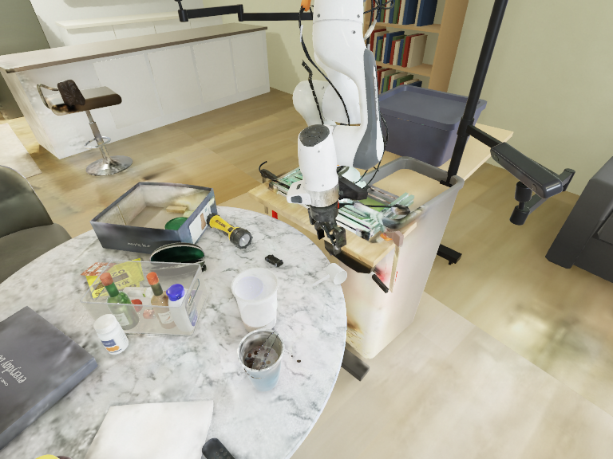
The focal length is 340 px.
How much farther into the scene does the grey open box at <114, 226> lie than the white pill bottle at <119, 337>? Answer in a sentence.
Measured from the camera, the grey open box at <114, 226> sits behind the white pill bottle at <119, 337> by 26.0 centimeters.
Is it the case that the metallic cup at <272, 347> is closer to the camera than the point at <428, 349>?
yes
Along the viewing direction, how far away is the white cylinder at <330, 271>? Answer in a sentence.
In camera coordinates, the white cylinder at <330, 271> has a depth of 100.5 centimeters.
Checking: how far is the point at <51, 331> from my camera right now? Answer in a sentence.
Relative to the camera, the point at <51, 331> sits at a depth of 84.9 centimeters.
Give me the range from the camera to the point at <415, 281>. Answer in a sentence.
From the viewpoint of this photo, the point at <415, 281> is 145.7 centimeters away.
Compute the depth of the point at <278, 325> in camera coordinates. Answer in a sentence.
Along the camera's viewing axis, the point at <278, 325> is 89.6 centimeters out.
